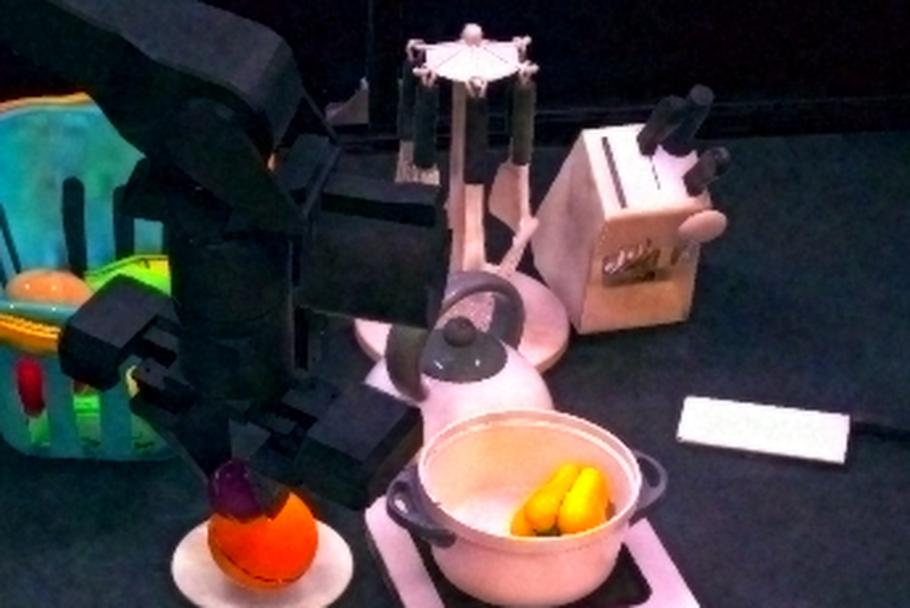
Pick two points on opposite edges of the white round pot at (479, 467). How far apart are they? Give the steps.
Actual size ≈ 12.3 cm
Edge pixels: (434, 436), (614, 565)
Size in pixels = √((614 − 434)² + (565 − 436)²) = 221 px
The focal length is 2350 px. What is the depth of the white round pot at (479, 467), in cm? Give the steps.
Distance = focal length × actual size / size in pixels = 2350 × 12.3 / 221 = 130.8 cm
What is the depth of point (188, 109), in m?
1.01
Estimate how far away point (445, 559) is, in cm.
125.7
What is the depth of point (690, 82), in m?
1.75
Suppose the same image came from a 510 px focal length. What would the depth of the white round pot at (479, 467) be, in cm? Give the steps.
Distance = focal length × actual size / size in pixels = 510 × 12.3 / 221 = 28.4 cm
